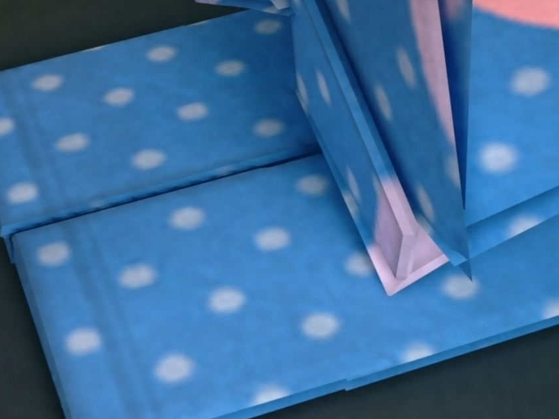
The spot at pixel (63, 120) appears at a camera distance of 0.432 metres.
The spot at pixel (60, 32) appears at a camera distance of 0.493 metres.
The spot at pixel (473, 55) appears at a camera distance of 0.360 metres.
The spot at pixel (418, 199) appears at a camera distance of 0.339 metres.
